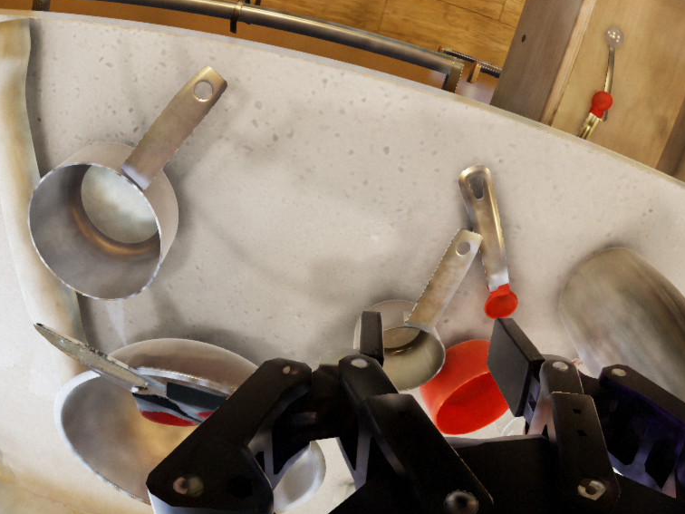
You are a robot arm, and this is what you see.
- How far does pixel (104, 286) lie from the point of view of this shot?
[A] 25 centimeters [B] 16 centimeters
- [A]
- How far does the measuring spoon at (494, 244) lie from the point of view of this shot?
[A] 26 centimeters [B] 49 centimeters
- [A]
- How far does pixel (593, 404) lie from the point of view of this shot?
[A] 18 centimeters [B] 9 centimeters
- [B]
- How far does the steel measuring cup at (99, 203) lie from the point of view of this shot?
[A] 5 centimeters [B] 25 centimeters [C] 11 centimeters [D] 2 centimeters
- [B]
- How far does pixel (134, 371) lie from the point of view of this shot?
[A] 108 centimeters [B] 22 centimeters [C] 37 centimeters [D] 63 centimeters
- [B]
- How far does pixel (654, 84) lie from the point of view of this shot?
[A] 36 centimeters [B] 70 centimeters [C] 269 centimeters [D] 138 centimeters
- [A]
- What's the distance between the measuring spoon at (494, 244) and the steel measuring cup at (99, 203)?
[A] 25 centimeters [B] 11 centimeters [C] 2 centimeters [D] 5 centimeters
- [A]
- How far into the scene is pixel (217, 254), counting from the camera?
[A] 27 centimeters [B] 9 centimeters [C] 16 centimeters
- [A]
